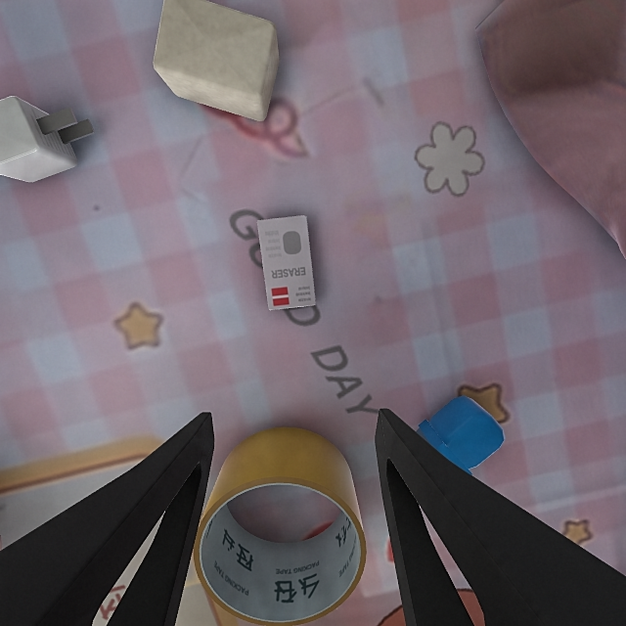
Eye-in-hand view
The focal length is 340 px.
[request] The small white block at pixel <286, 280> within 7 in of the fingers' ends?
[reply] yes
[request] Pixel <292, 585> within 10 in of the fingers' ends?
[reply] yes
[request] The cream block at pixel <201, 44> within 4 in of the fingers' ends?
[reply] no
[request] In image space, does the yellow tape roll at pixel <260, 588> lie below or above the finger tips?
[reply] below
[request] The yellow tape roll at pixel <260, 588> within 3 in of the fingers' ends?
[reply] no
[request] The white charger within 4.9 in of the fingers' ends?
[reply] no
